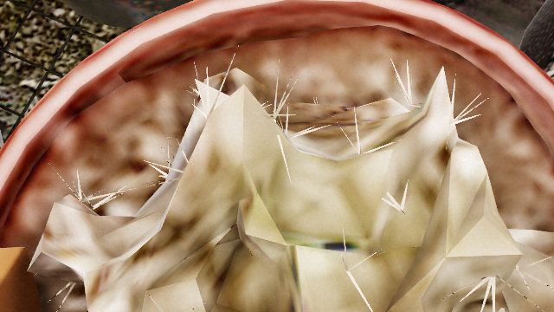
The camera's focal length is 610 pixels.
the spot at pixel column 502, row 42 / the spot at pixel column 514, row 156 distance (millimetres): 14
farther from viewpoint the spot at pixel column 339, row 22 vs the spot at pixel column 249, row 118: spot at pixel column 339, row 22
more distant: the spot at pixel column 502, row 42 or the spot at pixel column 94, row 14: spot at pixel column 94, row 14
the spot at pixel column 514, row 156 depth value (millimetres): 75
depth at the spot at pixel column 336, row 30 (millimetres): 74
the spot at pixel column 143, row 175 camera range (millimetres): 70
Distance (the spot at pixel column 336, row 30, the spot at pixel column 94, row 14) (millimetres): 119
